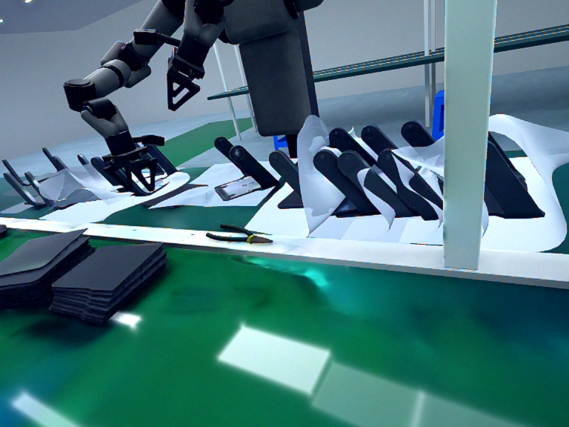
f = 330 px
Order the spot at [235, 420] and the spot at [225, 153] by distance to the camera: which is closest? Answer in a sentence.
When the spot at [235, 420] and the spot at [225, 153] are compared by distance to the camera, the closer is the spot at [235, 420].
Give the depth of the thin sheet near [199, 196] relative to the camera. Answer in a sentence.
From the lens, the thin sheet near [199, 196] is about 82.3 centimeters away.
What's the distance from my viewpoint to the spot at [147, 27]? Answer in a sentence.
From where the picture was taken, the spot at [147, 27] is about 92.1 centimeters away.
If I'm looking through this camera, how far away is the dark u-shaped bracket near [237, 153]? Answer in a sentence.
The dark u-shaped bracket near [237, 153] lies at roughly 73.9 centimeters from the camera.
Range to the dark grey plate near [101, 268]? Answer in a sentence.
The dark grey plate near [101, 268] has a depth from the camera of 56.8 centimeters.
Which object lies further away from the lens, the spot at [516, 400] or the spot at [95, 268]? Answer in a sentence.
Given the spot at [516, 400] and the spot at [95, 268], the farther one from the lens is the spot at [95, 268].
